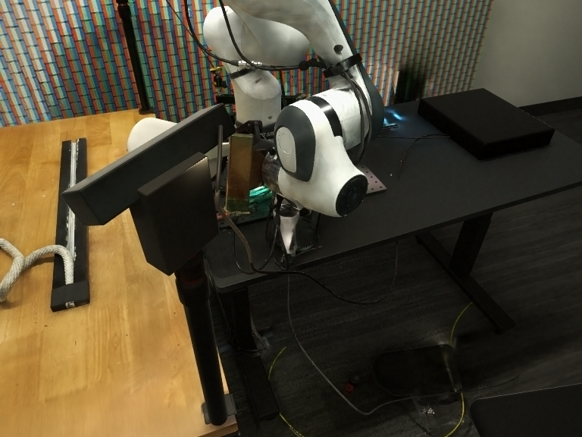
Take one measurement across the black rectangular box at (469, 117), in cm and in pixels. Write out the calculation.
Actual size ≈ 35.3 cm
Opposite edges: (432, 96), (527, 150)
Size in the image = √((527 - 432)² + (150 - 96)²) = 109 px
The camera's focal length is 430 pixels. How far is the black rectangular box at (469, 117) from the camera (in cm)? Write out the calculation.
Distance = focal length · actual size / size in the image = 430 · 35.3 / 109 = 139.3 cm
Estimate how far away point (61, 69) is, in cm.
159.4
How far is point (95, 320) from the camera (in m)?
0.84
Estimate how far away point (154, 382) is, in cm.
73.9
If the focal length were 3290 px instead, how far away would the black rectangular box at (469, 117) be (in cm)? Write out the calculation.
Distance = focal length · actual size / size in the image = 3290 · 35.3 / 109 = 1065.5 cm
